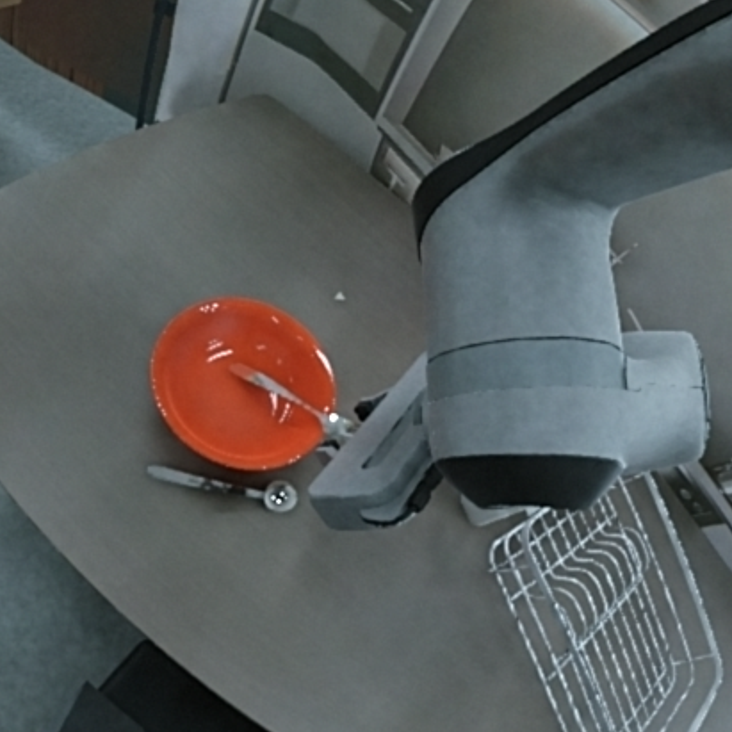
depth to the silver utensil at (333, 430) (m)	0.441
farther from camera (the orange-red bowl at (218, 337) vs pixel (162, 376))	orange-red bowl at (218, 337)
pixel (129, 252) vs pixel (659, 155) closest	pixel (659, 155)
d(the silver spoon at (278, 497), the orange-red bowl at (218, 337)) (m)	0.167
